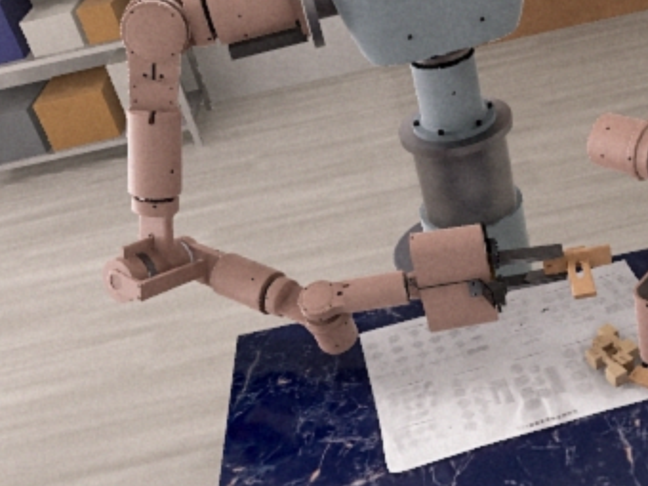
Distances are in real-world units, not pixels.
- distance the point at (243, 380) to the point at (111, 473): 1.2 metres.
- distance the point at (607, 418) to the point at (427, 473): 0.2 metres.
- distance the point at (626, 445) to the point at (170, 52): 0.8 metres.
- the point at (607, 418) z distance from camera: 1.1 metres.
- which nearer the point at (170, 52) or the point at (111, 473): The point at (170, 52).
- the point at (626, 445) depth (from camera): 1.0 metres.
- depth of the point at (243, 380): 1.3 metres.
